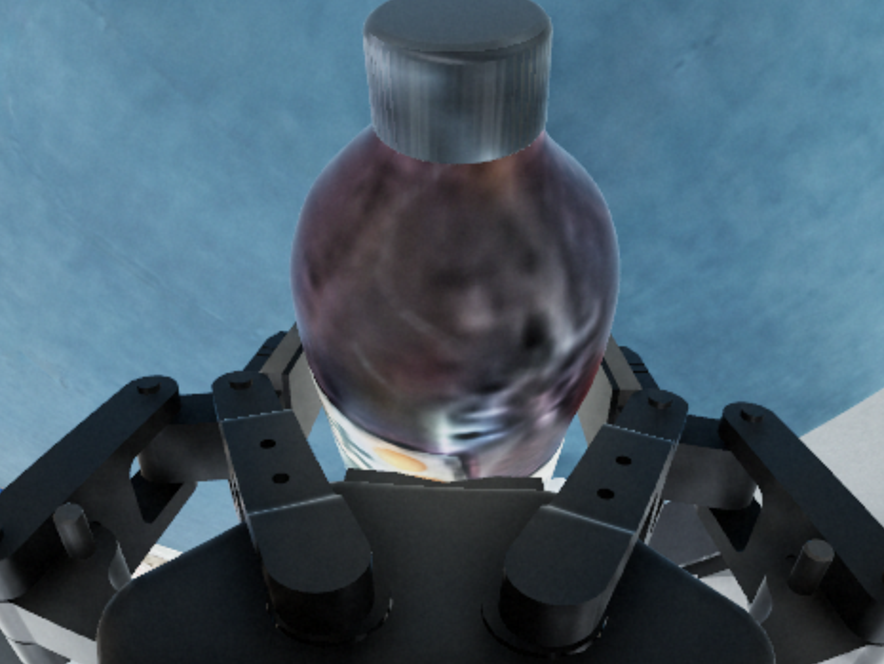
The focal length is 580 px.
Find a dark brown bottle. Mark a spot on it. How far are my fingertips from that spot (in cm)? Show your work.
Where the fingertips would meet: at (452, 356), depth ≈ 15.2 cm
Dark brown bottle: at (432, 320), depth ≈ 8.6 cm
Ahead = object depth - fingertip depth = 8.6 - 15.2 = -6.6 cm
Right of the fingertips ≈ -0.2 cm
Down from the fingertips ≈ -1.6 cm
Total distance = sqrt(ahead^2 + right^2 + down^2) = sqrt((-6.6)^2 + (-0.2)^2 + (-1.6)^2) = 6.8 cm
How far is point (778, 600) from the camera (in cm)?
6.4
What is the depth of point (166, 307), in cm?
28.4
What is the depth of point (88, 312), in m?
0.29
